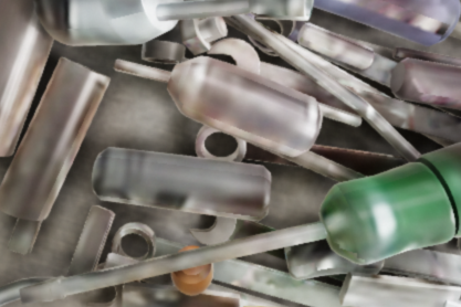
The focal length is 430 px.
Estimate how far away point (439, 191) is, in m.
0.133
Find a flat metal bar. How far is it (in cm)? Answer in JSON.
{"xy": [372, 297], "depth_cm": 15.8}
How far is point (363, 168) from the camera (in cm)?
16.7
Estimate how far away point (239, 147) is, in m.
0.165
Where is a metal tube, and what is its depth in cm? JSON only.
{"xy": [17, 51], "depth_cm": 15.3}
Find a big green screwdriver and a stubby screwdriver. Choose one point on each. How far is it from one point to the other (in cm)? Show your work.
Big green screwdriver: at (439, 184), depth ~ 13.4 cm
Stubby screwdriver: at (226, 108), depth ~ 13.5 cm
Gap in the image plane ~ 7.1 cm
Depth gap = 13.5 - 13.4 = 0.1 cm
Total distance = sqrt(gap in the image plane**2 + depth gap**2) = sqrt(7.1**2 + 0.1**2) = 7.1 cm
